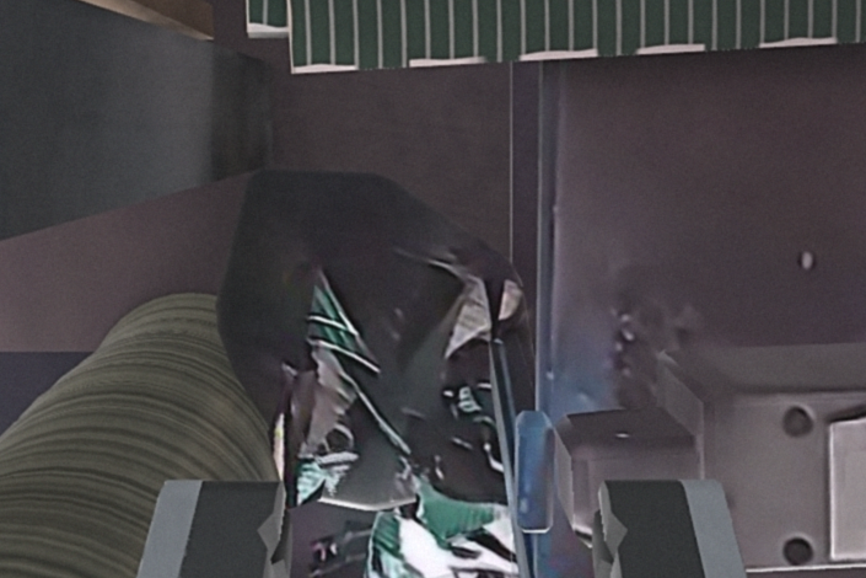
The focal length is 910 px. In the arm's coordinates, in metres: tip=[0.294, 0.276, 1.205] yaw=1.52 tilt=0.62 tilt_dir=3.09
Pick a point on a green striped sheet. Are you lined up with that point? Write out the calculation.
Green striped sheet: at (263, 16)
Where the gripper would land, going straight down: (441, 155)
Error right in the image ≈ -0.078 m
Error up in the image ≈ 0.095 m
Image right, in the arm's axes = (cos(yaw), sin(yaw)) = (cos(1.52), sin(1.52)) = (0.051, 0.999)
Image up, in the arm's axes = (-sin(yaw), cos(yaw)) = (-0.999, 0.051)
Move = error right × image right + error up × image up = -0.078 × (0.051, 0.999) + 0.095 × (-0.999, 0.051) = (-0.099, -0.073) m
Goal = tip + move = (0.294, 0.276) + (-0.099, -0.073) = (0.195, 0.203) m
Length of the move = √((-0.099)² + (-0.073)²) = 0.123 m
Lined up (within 0.02 m)? 0.123 ≥ 0.02, so no
